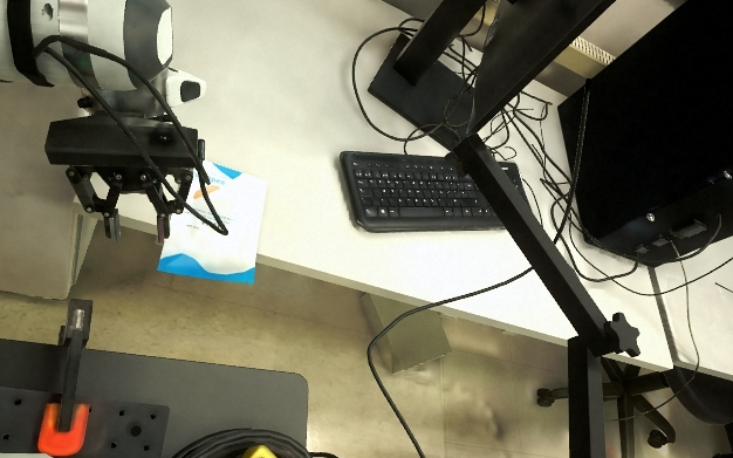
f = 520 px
* **the point at <569, 220> depth value:** 1.235 metres
* **the point at <150, 155> depth (from camera):** 0.502 metres
* **range the point at <436, 118> to the point at <122, 390>:** 0.866 metres
